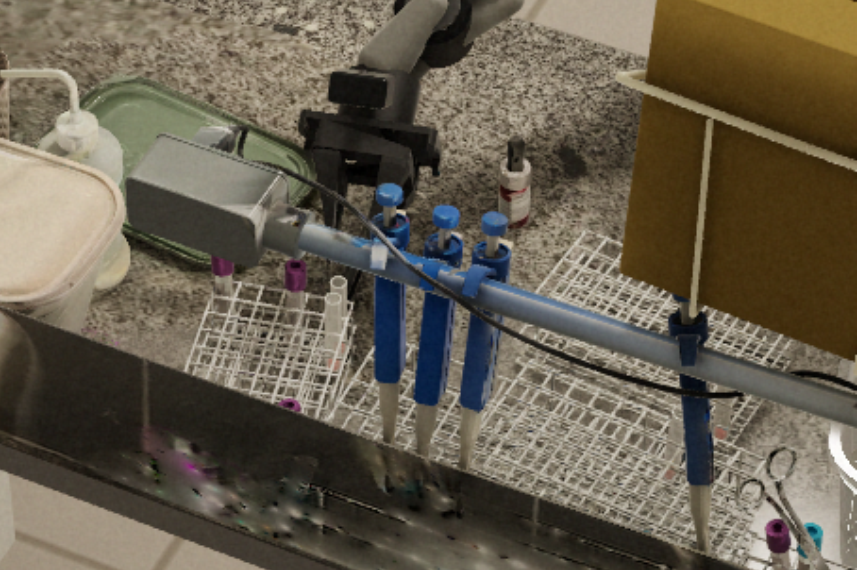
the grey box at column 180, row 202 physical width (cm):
7
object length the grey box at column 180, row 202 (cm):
12
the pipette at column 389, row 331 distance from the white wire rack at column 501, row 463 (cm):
15
